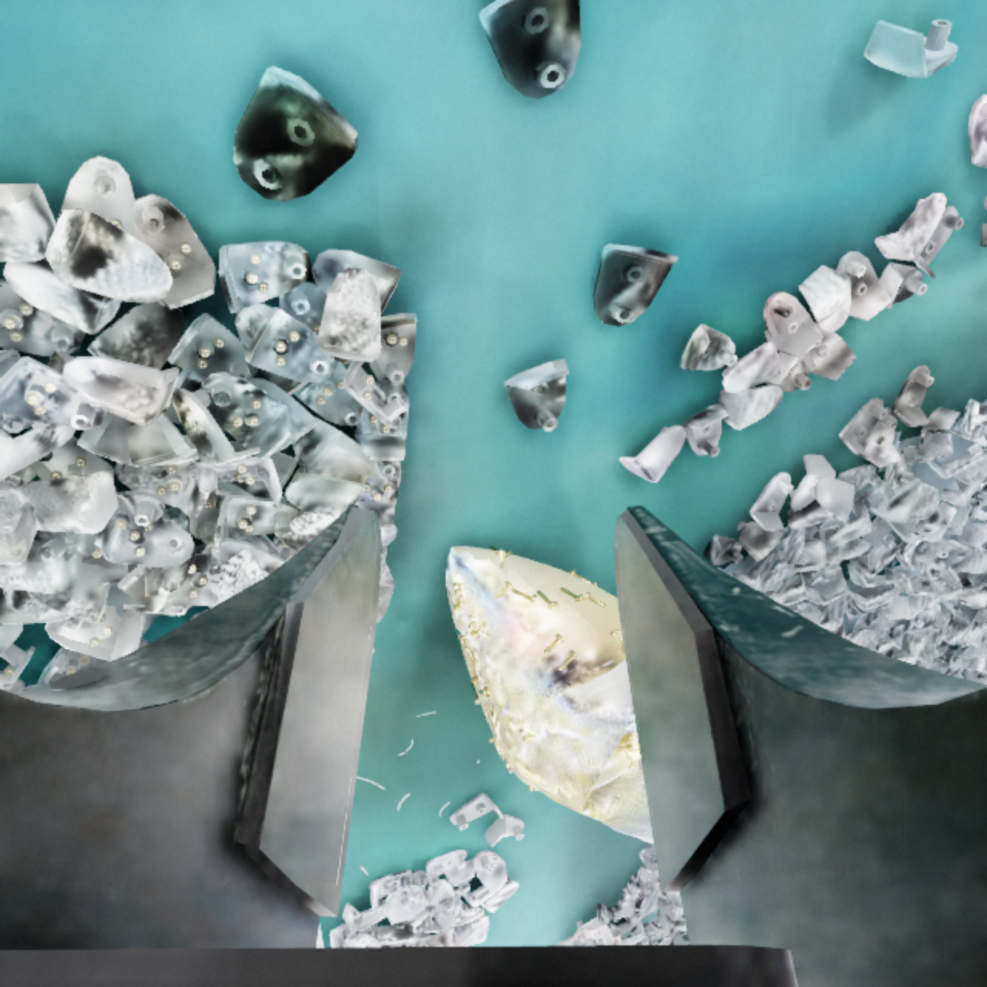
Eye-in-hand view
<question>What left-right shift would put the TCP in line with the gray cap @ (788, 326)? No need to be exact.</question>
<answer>0.12m to the right</answer>
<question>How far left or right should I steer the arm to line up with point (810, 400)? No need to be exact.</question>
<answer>0.15m to the right</answer>
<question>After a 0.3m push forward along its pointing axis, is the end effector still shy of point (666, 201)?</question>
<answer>No</answer>
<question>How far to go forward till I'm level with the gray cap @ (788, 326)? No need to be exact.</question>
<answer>Approximately 0.16m</answer>
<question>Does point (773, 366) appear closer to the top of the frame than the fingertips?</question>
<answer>Yes</answer>
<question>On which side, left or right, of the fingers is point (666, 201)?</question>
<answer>Right</answer>
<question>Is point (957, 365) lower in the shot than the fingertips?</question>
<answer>No</answer>
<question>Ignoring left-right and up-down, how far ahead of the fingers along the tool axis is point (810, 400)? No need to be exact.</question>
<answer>Approximately 0.16m</answer>
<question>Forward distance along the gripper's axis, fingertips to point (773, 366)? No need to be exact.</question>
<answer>Approximately 0.14m</answer>
